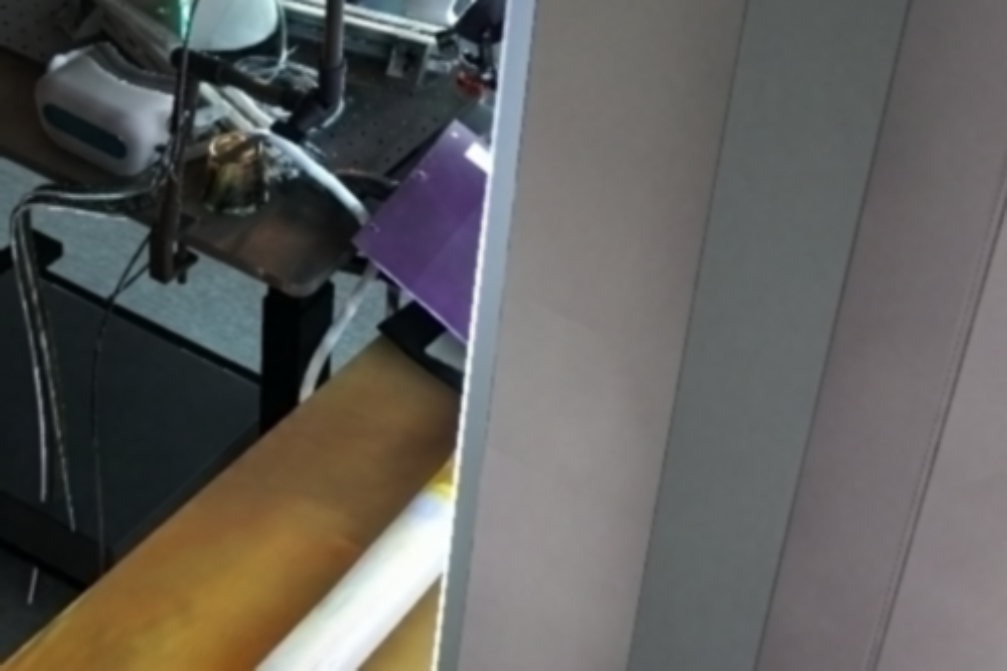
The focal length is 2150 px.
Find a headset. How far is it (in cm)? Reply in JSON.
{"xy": [137, 117], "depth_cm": 231.4}
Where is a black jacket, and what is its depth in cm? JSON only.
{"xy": [421, 325], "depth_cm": 235.6}
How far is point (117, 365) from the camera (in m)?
2.999
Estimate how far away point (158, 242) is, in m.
2.272
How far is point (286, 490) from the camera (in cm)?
215.2
